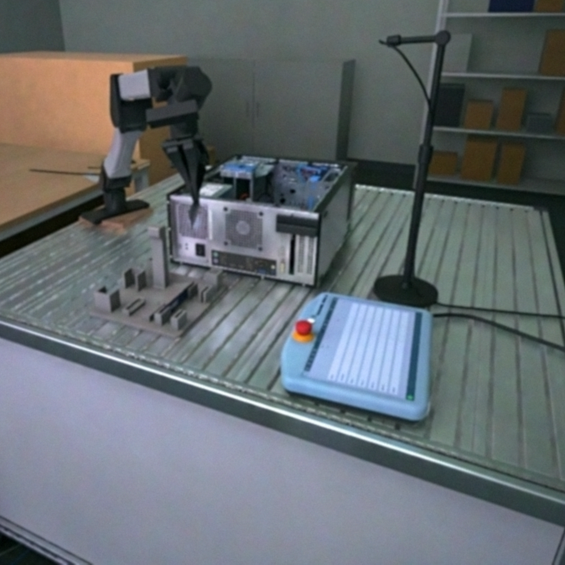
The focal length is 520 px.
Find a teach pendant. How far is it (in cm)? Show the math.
Location: (381, 374)
Edge pixels: (284, 344), (430, 370)
Apparent size = √((430 − 284)² + (370 − 344)²) = 148 px
Actual size ≈ 22.9 cm
Distance from the camera = focal length × actual size / apparent size = 520 × 22.9 / 148 = 80.5 cm
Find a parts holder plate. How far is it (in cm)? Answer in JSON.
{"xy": [137, 304], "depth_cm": 104.0}
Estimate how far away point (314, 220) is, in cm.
106.2
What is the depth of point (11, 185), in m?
2.002
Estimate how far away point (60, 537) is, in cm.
125.6
